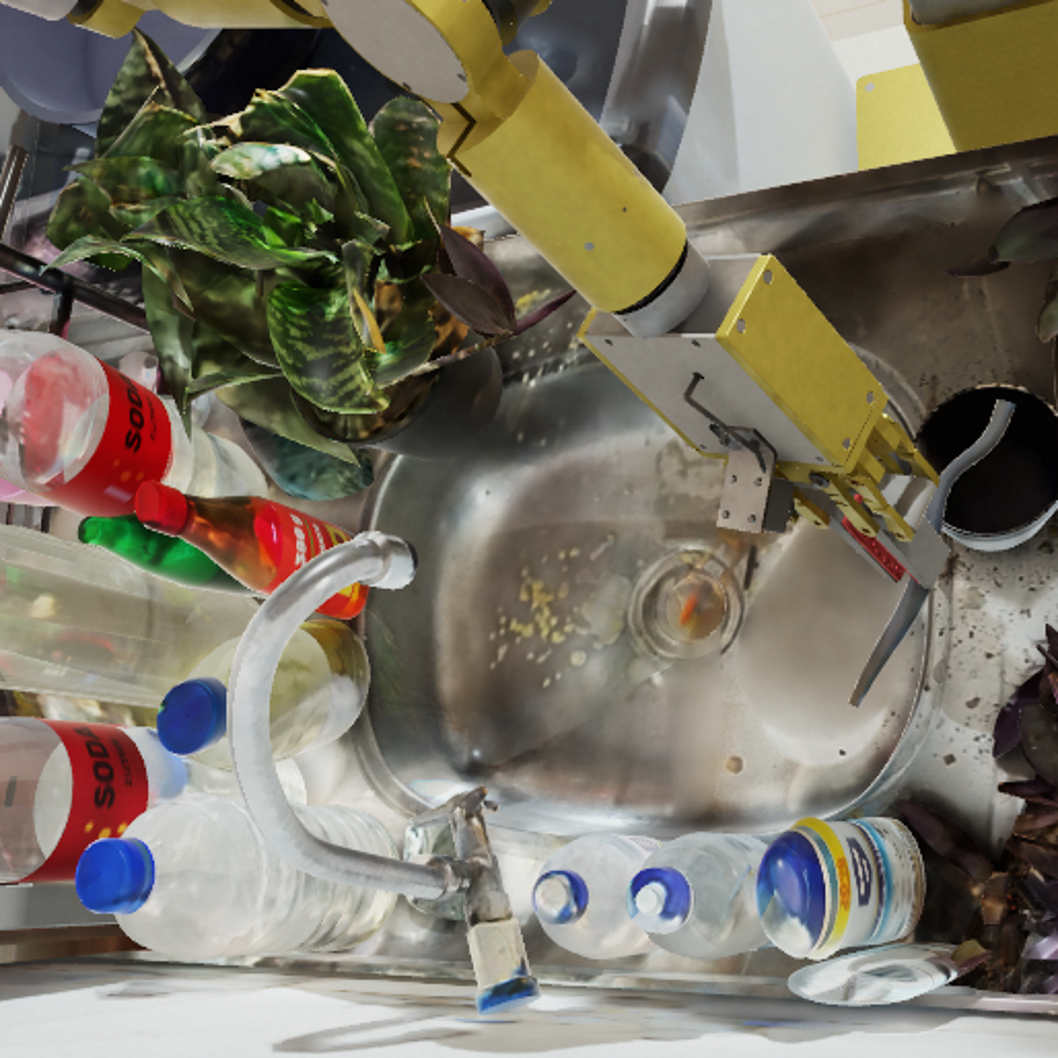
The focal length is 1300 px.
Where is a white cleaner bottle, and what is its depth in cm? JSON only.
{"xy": [847, 904], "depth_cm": 62.0}
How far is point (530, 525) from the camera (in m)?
1.08
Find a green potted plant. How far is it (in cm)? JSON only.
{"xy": [278, 330], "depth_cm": 79.6}
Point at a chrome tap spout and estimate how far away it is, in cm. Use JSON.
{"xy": [248, 750], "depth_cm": 50.7}
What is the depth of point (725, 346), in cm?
48.8
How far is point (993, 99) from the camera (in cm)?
119.0
